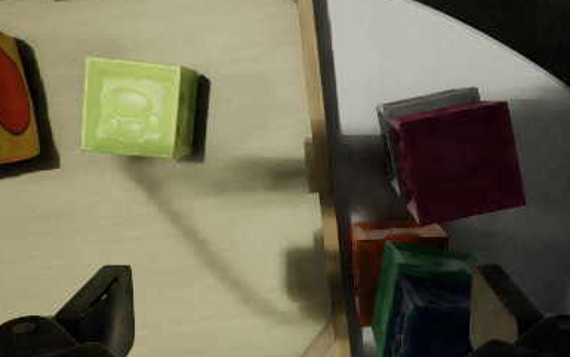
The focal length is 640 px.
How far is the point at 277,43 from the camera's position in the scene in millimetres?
408

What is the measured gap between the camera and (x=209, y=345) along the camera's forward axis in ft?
1.430

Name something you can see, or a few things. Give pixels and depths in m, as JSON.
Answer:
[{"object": "grey block", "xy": [404, 110], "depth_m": 0.364}, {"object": "pink block", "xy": [465, 150], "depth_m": 0.312}, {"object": "orange block", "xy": [367, 249], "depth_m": 0.376}, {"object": "lime green block", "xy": [117, 107], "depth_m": 0.369}]

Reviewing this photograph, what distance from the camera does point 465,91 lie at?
358mm

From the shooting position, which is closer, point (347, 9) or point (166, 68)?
point (166, 68)

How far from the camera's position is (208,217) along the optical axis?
42.4 cm

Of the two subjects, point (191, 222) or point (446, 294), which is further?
point (191, 222)

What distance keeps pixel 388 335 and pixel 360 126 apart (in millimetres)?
148

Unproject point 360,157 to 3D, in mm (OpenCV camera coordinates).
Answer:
(50, -14, 420)

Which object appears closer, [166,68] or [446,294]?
[446,294]

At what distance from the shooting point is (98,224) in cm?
42.9

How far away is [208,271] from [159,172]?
7.3 cm

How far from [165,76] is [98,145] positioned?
0.055 meters

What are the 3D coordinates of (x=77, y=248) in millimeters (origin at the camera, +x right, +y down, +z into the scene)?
(-138, 46, 432)

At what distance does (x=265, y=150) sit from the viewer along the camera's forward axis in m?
0.417

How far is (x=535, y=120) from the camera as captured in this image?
1.348 feet

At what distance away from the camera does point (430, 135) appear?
12.39 inches

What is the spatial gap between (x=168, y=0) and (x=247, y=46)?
58 mm
